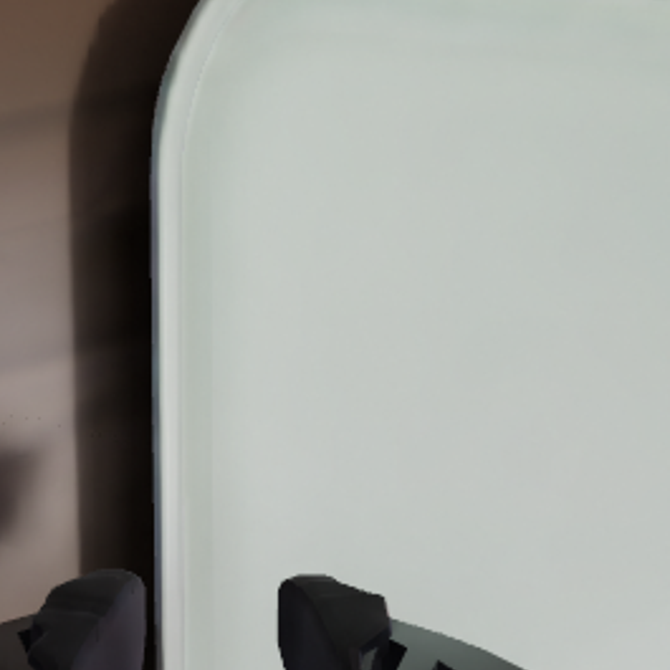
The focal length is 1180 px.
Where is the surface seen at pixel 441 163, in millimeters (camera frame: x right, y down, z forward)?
(15, -25, 179)

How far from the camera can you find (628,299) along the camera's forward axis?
0.20 m

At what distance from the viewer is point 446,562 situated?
7.31 inches

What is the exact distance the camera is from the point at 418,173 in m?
0.18

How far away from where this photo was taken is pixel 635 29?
198 millimetres

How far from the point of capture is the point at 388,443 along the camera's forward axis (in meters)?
0.18

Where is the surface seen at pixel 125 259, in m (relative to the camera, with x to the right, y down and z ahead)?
(-0.028, -0.010, 0.155)

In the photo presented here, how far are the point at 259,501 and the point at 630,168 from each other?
3.34 inches

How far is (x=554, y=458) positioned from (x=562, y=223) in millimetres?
38

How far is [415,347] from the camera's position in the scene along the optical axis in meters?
0.18

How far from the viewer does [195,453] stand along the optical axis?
0.519 ft

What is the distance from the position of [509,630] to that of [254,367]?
6.8 cm

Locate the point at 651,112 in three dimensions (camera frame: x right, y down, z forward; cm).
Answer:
(5.1, -3.5, 20.3)

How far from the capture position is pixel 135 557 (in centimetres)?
15.8

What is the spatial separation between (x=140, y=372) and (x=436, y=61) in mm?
63

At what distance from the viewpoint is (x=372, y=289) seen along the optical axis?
0.17 meters
